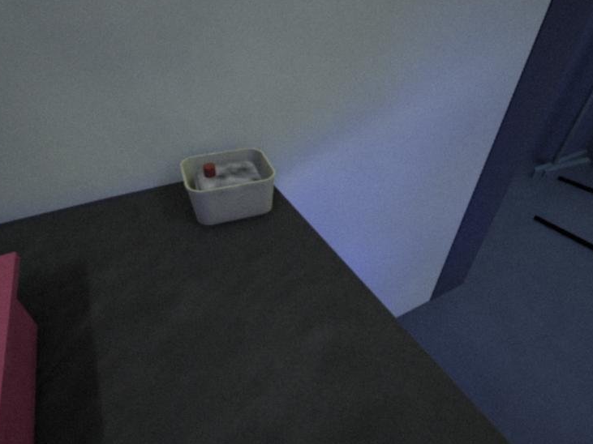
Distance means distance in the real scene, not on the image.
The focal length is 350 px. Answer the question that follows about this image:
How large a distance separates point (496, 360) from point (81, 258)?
120.7 centimetres

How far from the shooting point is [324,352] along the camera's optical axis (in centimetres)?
30.8

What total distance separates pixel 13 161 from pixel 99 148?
0.295 feet

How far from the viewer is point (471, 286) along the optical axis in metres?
1.352

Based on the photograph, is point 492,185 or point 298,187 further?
point 492,185

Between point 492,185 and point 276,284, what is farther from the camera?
point 492,185

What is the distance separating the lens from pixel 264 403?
0.896 ft

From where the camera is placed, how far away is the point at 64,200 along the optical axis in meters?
0.459

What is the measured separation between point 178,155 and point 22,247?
0.216 m

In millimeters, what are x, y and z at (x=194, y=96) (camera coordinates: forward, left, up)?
(465, 136, 168)

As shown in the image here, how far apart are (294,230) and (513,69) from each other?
678 millimetres

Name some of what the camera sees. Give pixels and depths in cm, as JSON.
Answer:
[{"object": "white tub", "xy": [254, 202], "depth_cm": 44.2}]

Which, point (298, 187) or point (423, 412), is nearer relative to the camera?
point (423, 412)

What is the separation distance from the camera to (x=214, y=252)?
1.334 ft

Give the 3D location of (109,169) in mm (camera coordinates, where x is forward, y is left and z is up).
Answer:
(465, 249, 69)

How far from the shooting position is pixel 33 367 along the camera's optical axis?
0.946 feet

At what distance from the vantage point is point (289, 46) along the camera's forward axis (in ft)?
1.610

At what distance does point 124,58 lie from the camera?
404 mm
